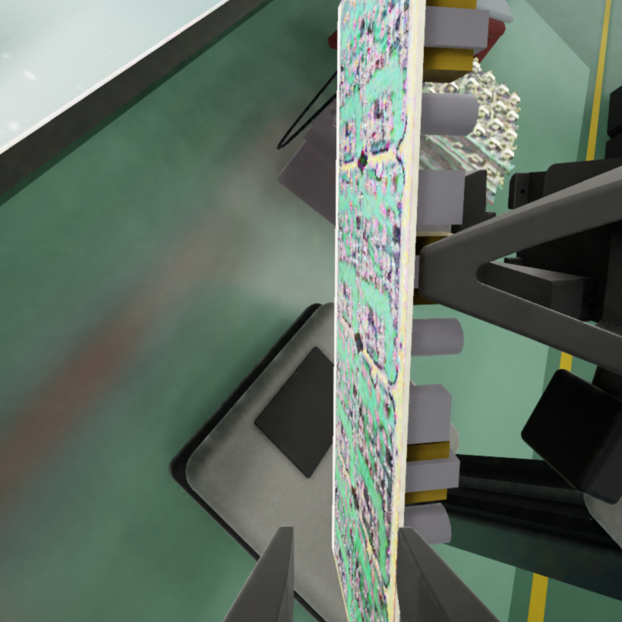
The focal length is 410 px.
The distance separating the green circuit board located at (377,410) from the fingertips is 60mm.
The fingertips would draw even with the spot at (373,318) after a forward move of 65mm.
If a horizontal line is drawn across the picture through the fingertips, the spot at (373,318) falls above it.
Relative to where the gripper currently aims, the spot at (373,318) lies 14mm to the right and 29mm up.
